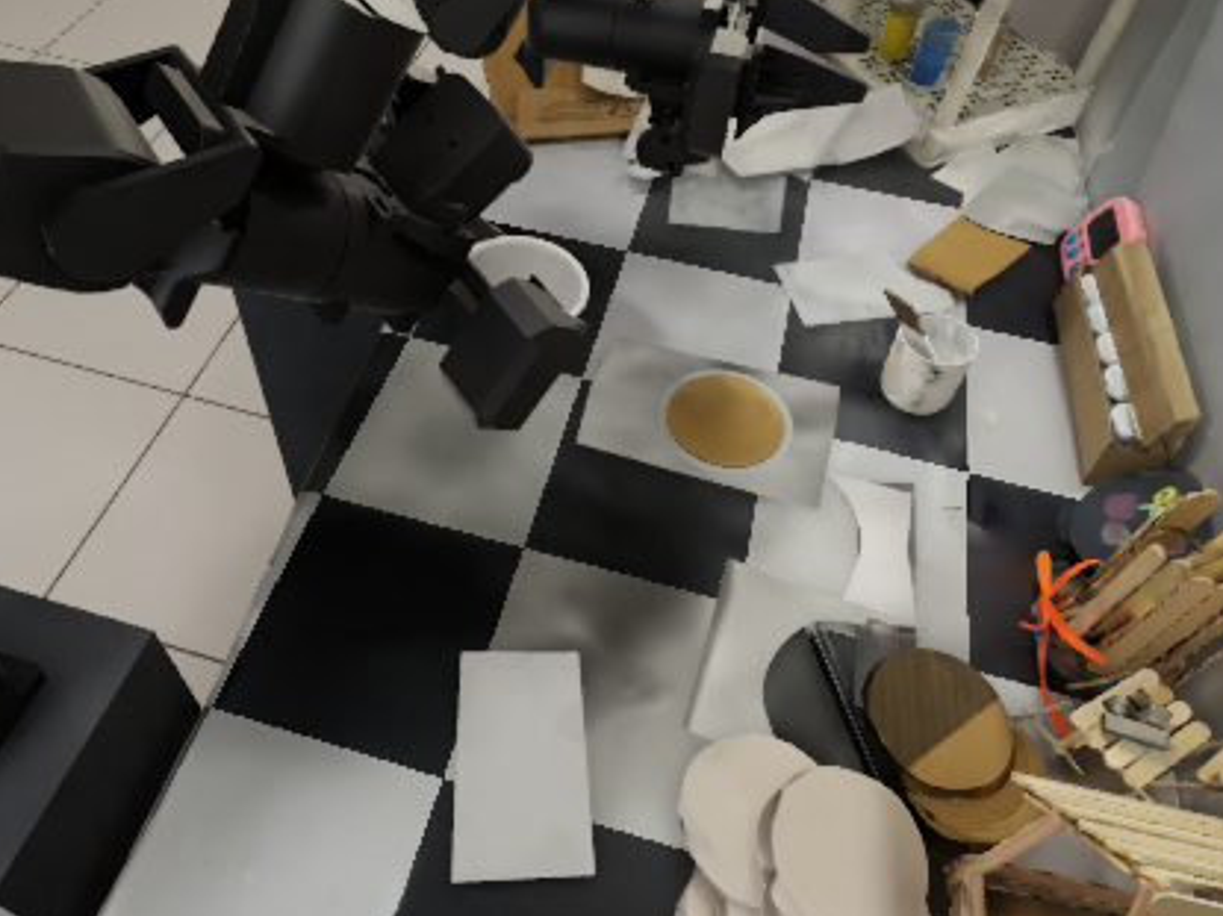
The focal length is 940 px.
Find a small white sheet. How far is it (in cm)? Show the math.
Location: (505, 752)
Edge pixels: (523, 651), (523, 876)
Apparent size = 876 − 651 = 225 px
True size ≈ 11.1 cm
Depth = focal length × true size ÷ apparent size = 940 × 11.1 ÷ 225 = 46.4 cm
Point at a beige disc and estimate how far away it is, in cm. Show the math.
Location: (717, 840)
Edge pixels: (708, 877), (763, 736)
Apparent size = √((763 − 708)² + (877 − 736)²) = 151 px
True size ≈ 7.3 cm
Depth = focal length × true size ÷ apparent size = 940 × 7.3 ÷ 151 = 45.4 cm
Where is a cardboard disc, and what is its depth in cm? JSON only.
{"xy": [926, 687], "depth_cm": 49.4}
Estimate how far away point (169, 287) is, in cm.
36.1
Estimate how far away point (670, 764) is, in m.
0.478
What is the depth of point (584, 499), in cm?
58.1
